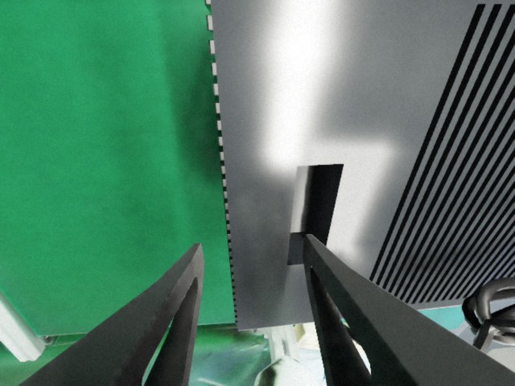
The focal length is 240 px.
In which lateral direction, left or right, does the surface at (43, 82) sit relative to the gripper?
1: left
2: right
1
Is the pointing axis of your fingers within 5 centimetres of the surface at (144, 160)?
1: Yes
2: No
2
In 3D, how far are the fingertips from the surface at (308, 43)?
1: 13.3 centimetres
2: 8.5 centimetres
2
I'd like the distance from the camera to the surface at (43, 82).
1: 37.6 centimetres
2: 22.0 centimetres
2
